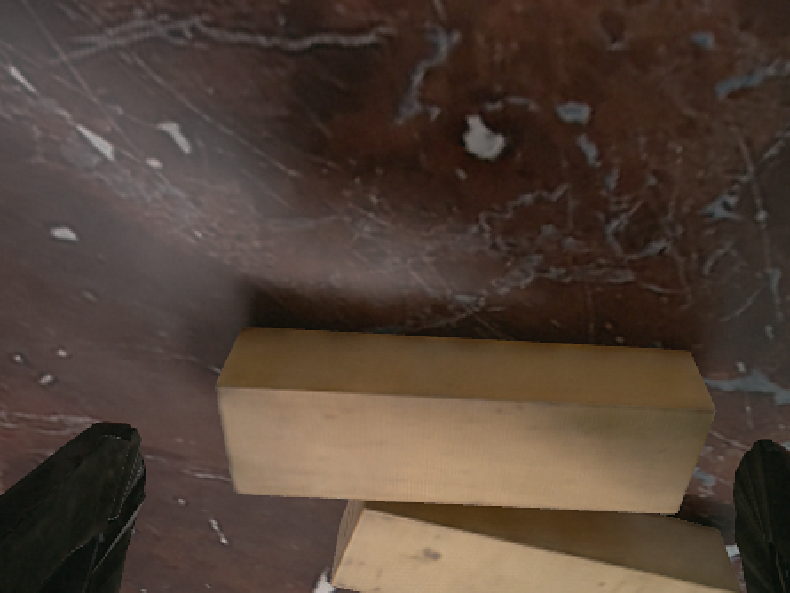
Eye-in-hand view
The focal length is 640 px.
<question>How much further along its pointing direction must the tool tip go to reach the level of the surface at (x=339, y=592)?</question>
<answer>10 mm.</answer>
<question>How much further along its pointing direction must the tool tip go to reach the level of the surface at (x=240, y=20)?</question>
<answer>22 mm.</answer>
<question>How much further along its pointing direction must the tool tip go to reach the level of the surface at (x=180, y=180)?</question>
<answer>19 mm.</answer>
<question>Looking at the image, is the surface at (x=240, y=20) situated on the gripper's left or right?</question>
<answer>Left.</answer>
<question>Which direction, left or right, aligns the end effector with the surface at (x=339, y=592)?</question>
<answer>Left.</answer>
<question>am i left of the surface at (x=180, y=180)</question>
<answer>No.</answer>
